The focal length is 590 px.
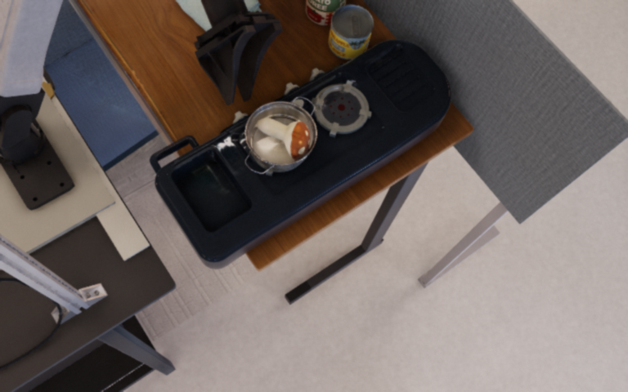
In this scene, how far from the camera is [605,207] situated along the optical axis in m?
1.644

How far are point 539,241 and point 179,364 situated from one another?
0.991 metres

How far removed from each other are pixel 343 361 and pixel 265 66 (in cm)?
80.6

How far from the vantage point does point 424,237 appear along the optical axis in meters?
1.572

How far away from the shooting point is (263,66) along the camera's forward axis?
0.934 m

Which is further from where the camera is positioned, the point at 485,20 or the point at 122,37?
the point at 122,37

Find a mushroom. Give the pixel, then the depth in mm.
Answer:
[287,134], 792 mm

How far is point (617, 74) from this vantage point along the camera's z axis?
71.47 inches

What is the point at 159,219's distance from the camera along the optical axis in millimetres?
1536

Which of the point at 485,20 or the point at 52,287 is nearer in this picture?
the point at 52,287

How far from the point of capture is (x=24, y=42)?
2.217 ft

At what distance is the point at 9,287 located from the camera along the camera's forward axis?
0.785 m

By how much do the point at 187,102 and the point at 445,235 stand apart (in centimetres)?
90.5

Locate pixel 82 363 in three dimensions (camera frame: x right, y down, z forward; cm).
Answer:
(-48.1, 35.0, 122.5)

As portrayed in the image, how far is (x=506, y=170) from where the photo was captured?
923mm

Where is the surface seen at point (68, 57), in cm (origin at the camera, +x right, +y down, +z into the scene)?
(-48.1, -27.1, 115.1)

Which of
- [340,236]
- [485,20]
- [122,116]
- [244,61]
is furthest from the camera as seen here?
[340,236]

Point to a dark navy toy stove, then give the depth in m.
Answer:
(246,207), 0.830 m

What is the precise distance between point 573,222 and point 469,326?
16.94 inches
